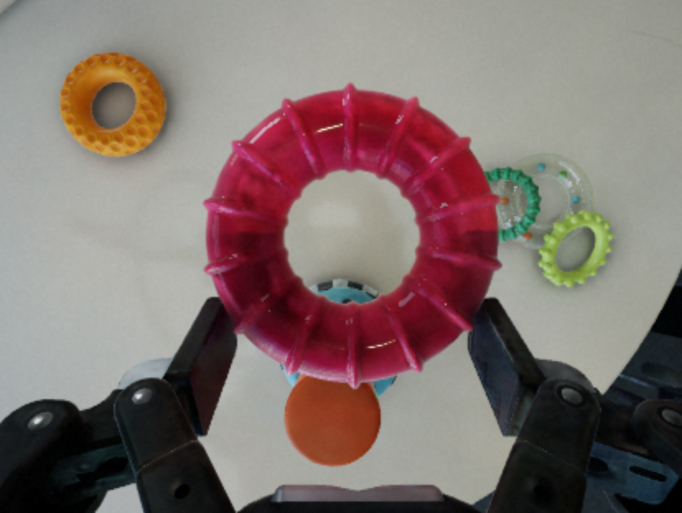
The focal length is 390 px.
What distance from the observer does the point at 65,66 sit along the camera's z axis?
0.364 m

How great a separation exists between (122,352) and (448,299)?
0.340 meters

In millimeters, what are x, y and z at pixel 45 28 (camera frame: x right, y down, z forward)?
(-270, -207, 366)

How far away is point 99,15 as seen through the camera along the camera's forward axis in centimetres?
36.5

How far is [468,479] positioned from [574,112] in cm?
34.4

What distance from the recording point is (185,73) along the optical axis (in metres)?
0.362

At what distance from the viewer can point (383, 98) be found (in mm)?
119

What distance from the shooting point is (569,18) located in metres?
0.360

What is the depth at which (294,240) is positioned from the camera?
13.99 inches

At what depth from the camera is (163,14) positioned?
0.365 m

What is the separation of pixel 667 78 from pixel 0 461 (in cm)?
49.9

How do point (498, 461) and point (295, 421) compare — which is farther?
point (498, 461)

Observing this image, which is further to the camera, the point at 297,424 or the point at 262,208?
the point at 297,424

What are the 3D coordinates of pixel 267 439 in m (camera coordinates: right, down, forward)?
(-0.066, 0.166, 0.349)

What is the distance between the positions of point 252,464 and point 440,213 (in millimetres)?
325

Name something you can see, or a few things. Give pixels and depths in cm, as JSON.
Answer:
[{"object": "clear ring rattle", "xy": [567, 174], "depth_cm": 33.3}, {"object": "orange ring", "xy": [112, 63], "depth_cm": 33.9}, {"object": "red ring", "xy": [361, 353], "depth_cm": 11.3}, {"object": "dark green ring", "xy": [532, 213], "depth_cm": 31.8}]

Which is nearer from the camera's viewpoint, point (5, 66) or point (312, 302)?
point (312, 302)

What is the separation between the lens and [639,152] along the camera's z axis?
13.94 inches
